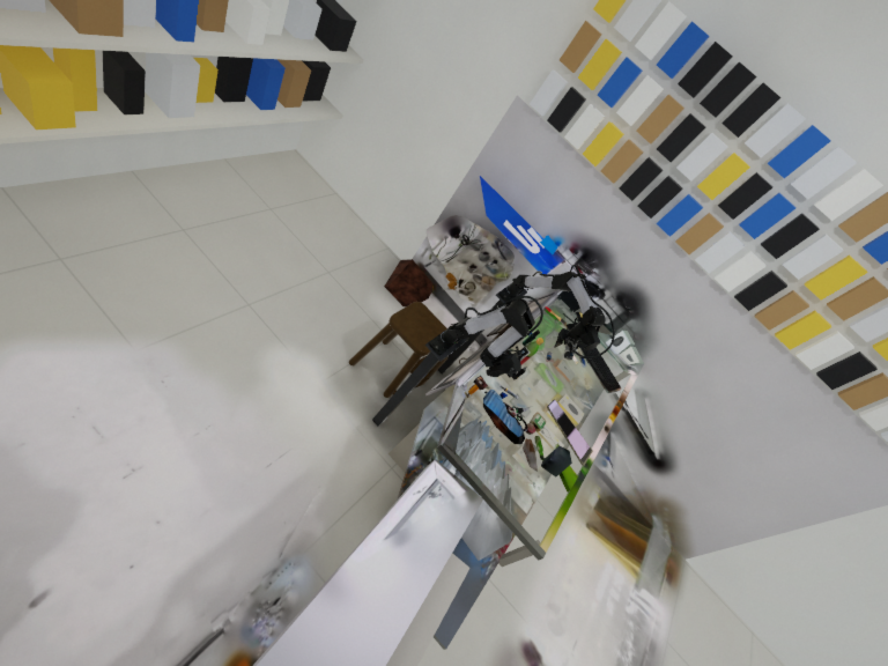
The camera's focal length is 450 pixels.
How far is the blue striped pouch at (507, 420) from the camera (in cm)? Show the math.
Physical size ≈ 24.1 cm
Endpoints: (484, 397), (524, 438)
Size in pixels = √((524 - 484)² + (438 - 397)²) = 57 px
Distance from the camera = focal length · physical size / size in pixels = 450 · 24.1 / 57 = 190.3 cm
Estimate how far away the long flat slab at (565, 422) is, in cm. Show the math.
Physical size ≈ 28.5 cm
Endpoints: (552, 401), (587, 458)
Size in pixels = √((587 - 552)² + (458 - 401)²) = 67 px
Distance from the camera = focal length · physical size / size in pixels = 450 · 28.5 / 67 = 191.4 cm
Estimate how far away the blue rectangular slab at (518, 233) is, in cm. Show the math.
Physical size ≈ 58.4 cm
Endpoints: (483, 197), (554, 269)
Size in pixels = √((554 - 483)² + (269 - 197)²) = 101 px
Distance from the camera = focal length · physical size / size in pixels = 450 · 58.4 / 101 = 260.2 cm
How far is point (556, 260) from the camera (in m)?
2.61
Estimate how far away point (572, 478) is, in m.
1.83
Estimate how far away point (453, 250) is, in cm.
300.5
